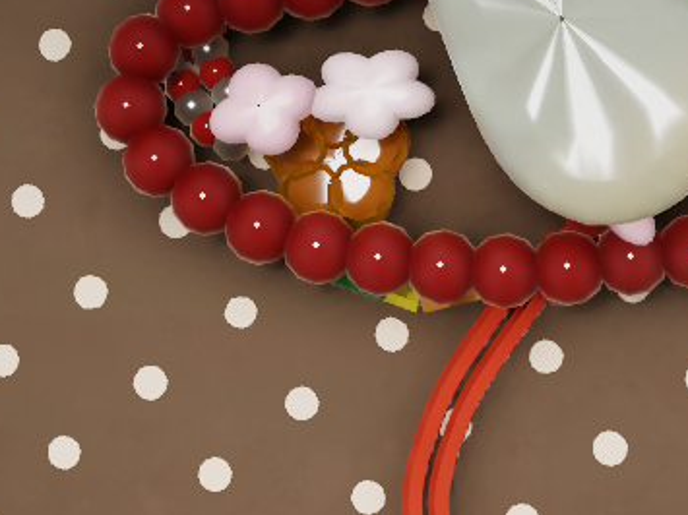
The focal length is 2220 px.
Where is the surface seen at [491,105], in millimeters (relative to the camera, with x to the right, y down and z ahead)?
(15, -15, 222)

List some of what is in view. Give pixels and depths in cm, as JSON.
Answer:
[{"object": "red bead bracelet", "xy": [179, 6], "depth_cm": 23.5}, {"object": "pale green pendant", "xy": [568, 16], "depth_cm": 22.0}]

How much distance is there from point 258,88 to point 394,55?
0.01m

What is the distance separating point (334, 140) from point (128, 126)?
0.02 metres

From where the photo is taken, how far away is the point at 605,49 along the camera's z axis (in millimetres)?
220

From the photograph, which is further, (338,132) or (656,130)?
(338,132)

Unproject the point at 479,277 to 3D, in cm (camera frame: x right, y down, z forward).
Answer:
(1.4, 0.2, 23.0)

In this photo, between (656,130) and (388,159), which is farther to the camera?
(388,159)

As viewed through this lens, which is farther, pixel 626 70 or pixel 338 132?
pixel 338 132

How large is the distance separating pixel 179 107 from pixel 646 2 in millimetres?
54

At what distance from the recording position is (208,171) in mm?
234

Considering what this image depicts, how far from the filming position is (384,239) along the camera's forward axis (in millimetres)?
231

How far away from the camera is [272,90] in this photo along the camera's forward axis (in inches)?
9.07

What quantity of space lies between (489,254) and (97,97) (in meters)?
0.04

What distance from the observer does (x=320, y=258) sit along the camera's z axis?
23.1 cm

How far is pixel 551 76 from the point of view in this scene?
0.723ft

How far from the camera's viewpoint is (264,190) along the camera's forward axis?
236 mm

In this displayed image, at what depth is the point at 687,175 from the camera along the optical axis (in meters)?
0.22
